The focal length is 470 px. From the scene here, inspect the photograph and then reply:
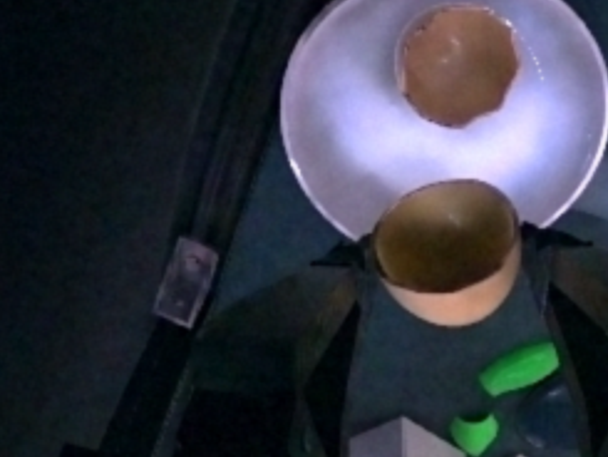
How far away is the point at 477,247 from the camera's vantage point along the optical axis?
15.0cm

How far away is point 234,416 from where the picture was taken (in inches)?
2.94

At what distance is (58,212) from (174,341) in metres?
0.139

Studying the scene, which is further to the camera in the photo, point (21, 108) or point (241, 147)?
point (241, 147)

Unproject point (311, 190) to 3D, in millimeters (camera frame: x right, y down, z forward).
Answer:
(3, -14, 177)

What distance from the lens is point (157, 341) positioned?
20.3 cm

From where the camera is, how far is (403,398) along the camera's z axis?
0.290 m

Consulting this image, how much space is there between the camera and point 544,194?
17.3 cm

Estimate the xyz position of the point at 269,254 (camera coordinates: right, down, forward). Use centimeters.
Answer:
(-1.8, 1.3, 24.0)

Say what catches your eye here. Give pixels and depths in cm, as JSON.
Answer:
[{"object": "green tapered toy", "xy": [519, 366], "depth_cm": 24.6}]

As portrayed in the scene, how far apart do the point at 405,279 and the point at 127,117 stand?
96 millimetres

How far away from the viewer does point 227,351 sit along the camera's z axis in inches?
3.12

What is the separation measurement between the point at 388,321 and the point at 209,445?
19.1cm

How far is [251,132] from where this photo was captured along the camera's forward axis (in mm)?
184

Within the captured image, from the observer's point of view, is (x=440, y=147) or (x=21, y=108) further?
(x=440, y=147)

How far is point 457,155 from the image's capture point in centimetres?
18.7

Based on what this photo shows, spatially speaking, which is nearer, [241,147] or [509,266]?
[509,266]

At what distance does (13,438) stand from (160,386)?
0.326ft
